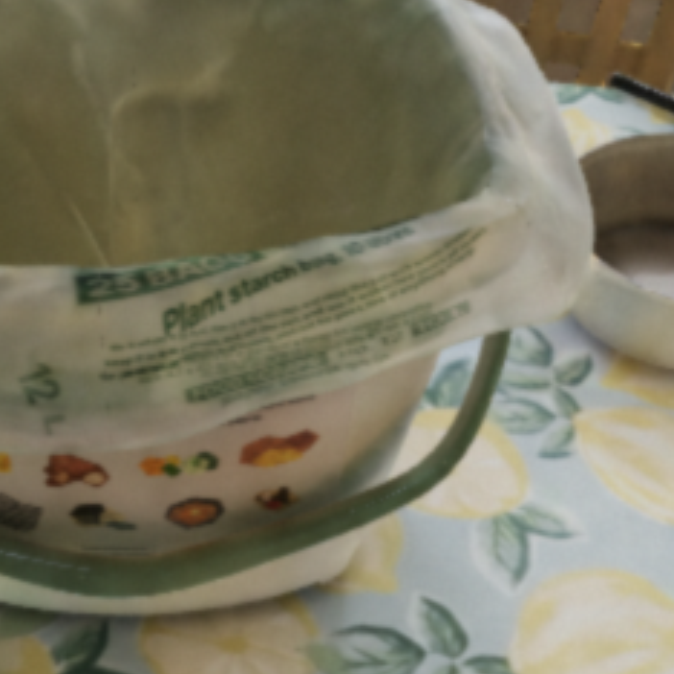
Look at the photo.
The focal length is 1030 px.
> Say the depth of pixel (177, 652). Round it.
The depth is 17in.
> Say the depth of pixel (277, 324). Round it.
The depth is 12in.
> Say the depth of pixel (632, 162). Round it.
The depth is 26in.
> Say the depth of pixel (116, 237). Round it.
The depth is 18in.
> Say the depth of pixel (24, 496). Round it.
The depth is 14in.
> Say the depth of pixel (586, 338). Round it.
The depth is 24in.
